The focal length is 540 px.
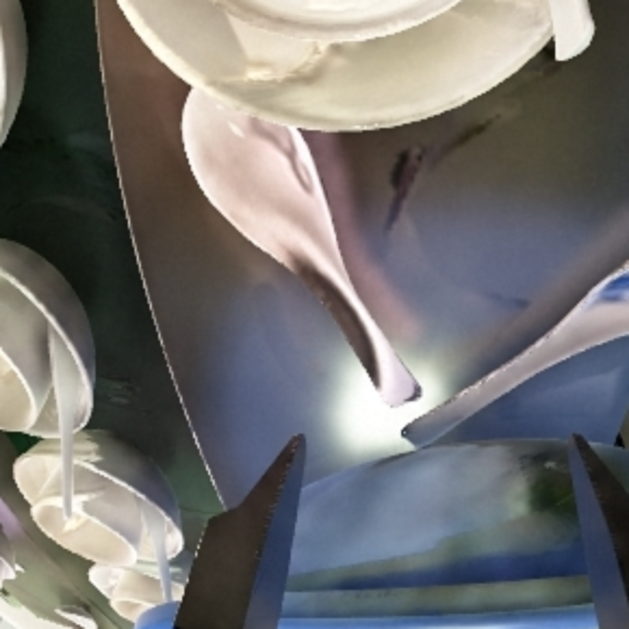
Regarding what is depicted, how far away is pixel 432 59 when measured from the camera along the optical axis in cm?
11.2

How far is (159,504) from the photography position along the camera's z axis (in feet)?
0.947

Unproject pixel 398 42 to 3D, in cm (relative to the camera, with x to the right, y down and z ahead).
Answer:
(1.9, -6.7, 11.9)

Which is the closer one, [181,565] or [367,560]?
[367,560]

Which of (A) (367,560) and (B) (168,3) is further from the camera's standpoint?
(A) (367,560)

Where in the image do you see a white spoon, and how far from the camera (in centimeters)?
(621,313), 17.6 centimeters

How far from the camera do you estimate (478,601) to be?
4.57 inches

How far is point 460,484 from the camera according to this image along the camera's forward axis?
0.591 feet

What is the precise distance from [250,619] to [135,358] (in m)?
0.216

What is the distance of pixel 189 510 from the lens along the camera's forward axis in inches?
14.85

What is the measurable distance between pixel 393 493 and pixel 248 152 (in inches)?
5.00

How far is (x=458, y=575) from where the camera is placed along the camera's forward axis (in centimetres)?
14.3

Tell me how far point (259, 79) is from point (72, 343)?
0.152m

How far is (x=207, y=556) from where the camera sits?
99 millimetres

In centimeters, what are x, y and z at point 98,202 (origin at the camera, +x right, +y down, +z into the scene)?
(-10.0, -4.6, 22.9)

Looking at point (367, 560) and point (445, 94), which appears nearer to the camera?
point (445, 94)

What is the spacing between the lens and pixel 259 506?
0.110m
